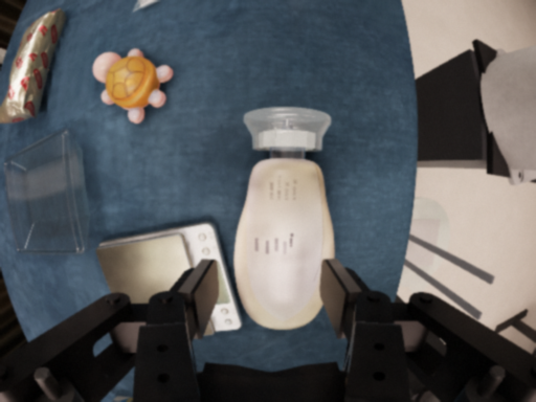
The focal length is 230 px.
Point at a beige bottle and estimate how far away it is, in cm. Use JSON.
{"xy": [282, 258], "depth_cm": 14.1}
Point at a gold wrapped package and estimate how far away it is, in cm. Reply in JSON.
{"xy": [21, 104], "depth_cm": 13.3}
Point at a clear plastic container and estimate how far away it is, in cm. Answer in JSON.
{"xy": [43, 215], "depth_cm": 15.6}
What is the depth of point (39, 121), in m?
0.17
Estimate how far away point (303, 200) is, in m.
0.14
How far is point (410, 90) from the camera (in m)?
0.17
